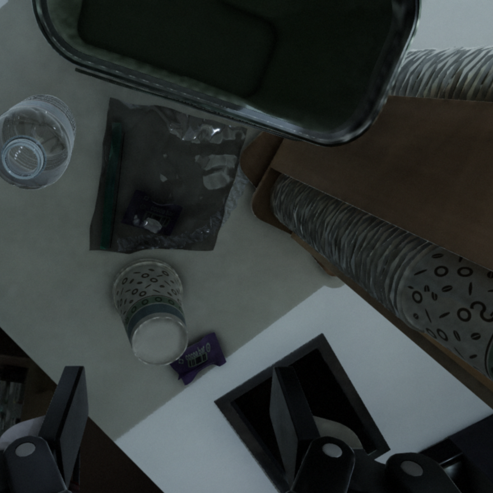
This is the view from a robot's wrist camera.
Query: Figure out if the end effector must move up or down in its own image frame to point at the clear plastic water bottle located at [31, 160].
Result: up
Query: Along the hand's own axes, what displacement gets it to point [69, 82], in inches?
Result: 4.5 inches left, 3.8 inches up and 15.0 inches forward
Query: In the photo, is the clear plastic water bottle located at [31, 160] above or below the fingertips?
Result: above
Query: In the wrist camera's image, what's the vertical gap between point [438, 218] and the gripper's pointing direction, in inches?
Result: 1.0 inches up
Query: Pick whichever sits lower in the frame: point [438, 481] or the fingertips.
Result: point [438, 481]
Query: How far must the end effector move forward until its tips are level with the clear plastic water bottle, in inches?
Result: 12.9 inches
